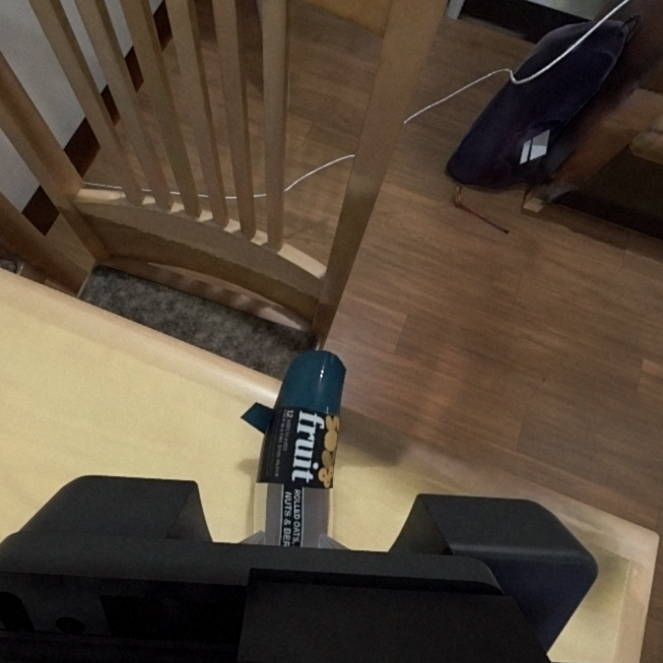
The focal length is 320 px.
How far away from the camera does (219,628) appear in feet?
0.10

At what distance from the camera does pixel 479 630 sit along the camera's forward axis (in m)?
0.03

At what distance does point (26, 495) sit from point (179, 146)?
405mm

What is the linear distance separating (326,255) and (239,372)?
988mm

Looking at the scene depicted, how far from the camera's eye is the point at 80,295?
53.0cm

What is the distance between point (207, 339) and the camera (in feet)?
1.74

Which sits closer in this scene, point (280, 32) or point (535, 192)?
point (280, 32)

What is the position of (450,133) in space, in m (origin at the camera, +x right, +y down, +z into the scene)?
(0.409, -0.701, 1.438)

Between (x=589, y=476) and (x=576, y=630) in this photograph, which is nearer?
(x=576, y=630)

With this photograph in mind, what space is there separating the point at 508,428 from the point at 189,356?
3.554ft

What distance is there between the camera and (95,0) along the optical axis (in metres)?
0.31

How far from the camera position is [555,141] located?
50.81 inches

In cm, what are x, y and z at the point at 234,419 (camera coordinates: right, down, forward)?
(-7.0, 6.4, 19.7)

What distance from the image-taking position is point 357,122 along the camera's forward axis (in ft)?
4.59

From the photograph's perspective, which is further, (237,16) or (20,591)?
(237,16)

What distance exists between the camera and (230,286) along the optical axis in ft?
3.50

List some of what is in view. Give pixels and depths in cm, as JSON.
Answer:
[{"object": "snack bar wrapper", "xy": [279, 514], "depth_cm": 12.5}]

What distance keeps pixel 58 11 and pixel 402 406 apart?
994mm
